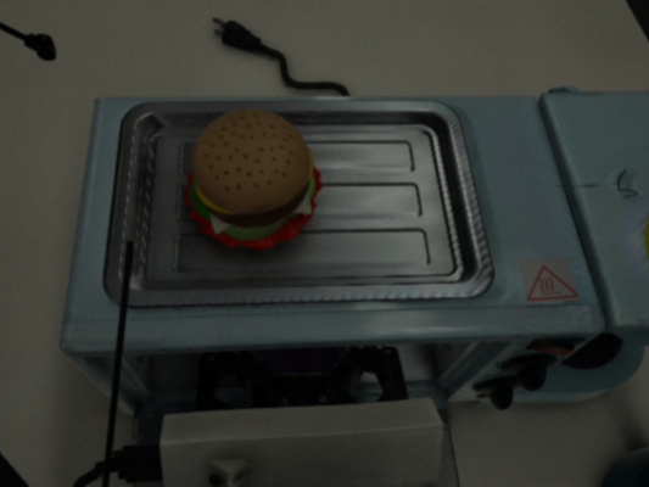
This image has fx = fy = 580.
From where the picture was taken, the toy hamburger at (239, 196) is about 31 cm away.
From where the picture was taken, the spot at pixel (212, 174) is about 31 cm away.
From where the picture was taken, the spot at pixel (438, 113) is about 41 cm away.
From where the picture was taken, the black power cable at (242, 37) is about 69 cm away.
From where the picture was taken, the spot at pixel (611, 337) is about 52 cm away.
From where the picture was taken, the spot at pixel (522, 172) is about 40 cm away.
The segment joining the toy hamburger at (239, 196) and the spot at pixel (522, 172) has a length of 20 cm.
